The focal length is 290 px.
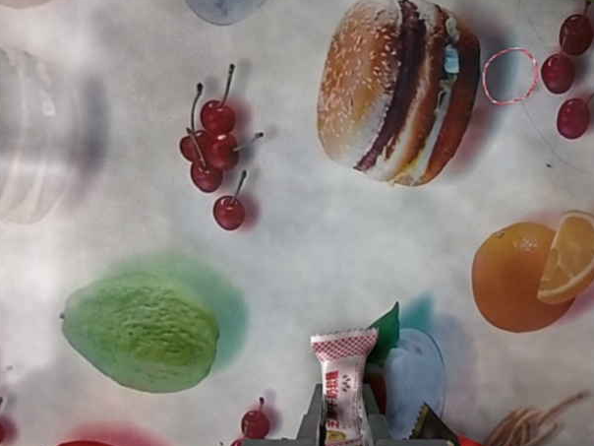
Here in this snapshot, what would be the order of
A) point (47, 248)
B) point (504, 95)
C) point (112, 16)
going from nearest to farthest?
point (504, 95) → point (112, 16) → point (47, 248)

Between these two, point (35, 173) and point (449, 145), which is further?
point (35, 173)

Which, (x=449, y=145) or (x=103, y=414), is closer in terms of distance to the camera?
(x=449, y=145)

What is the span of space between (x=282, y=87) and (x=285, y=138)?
2.7cm

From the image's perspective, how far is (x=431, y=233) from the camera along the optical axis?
6.30 inches

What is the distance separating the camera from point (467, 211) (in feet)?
0.509

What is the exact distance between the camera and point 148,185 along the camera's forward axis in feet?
0.601

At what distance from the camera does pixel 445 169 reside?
0.507ft

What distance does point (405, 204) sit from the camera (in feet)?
0.528

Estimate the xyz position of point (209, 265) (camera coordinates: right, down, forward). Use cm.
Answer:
(-4.8, 2.5, 18.4)

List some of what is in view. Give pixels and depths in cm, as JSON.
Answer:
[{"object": "pink white wrapped candy", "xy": [338, 364], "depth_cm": 16.1}]

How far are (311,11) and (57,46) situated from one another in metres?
0.139

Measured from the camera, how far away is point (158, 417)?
0.201m

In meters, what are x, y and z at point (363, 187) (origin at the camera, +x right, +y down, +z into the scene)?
(0.041, -0.021, 0.164)

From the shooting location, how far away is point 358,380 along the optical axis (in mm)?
160

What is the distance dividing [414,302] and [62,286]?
0.691 ft

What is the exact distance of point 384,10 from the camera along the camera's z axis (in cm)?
15.1

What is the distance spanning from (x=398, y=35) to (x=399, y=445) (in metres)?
0.190
